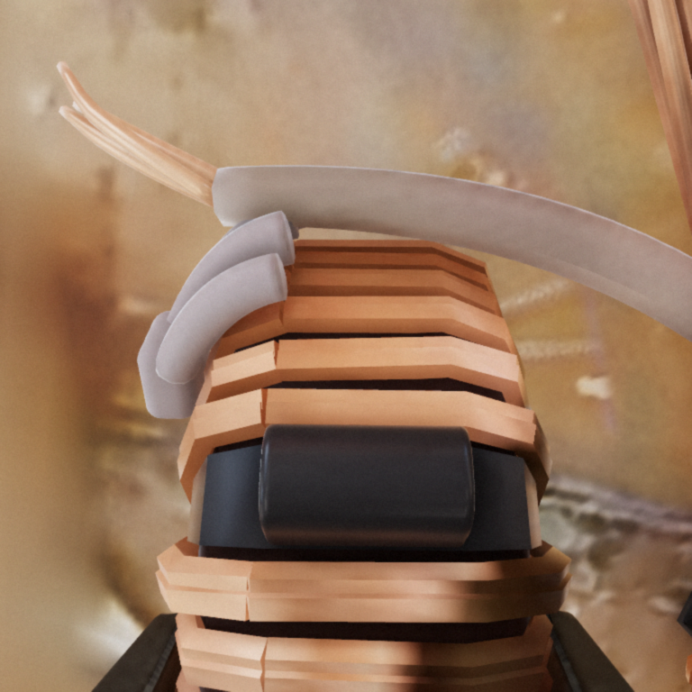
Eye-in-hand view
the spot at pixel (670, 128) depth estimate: 0.086 m
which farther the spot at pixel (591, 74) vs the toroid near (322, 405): The spot at pixel (591, 74)
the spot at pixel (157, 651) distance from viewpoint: 0.084 m
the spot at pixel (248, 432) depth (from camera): 0.075 m
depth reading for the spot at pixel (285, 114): 0.215 m
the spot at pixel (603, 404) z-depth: 0.224 m
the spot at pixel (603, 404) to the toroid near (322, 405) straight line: 0.174 m
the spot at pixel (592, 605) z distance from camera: 0.244 m
